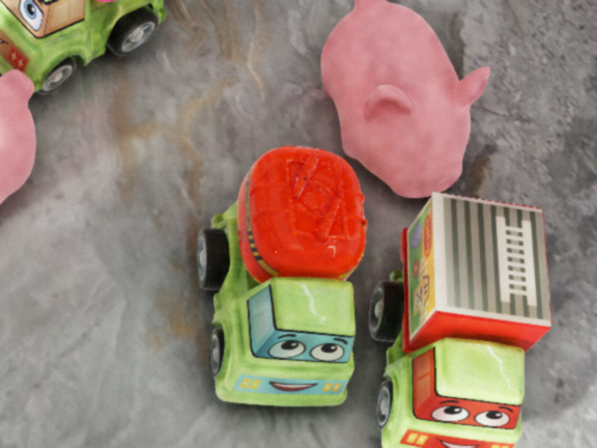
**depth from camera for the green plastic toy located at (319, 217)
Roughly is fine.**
29 cm

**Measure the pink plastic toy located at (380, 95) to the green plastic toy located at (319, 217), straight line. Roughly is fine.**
4 cm

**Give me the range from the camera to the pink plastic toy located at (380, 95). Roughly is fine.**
31 cm

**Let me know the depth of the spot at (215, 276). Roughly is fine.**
30 cm

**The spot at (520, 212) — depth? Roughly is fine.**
30 cm

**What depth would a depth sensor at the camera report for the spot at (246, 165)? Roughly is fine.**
33 cm

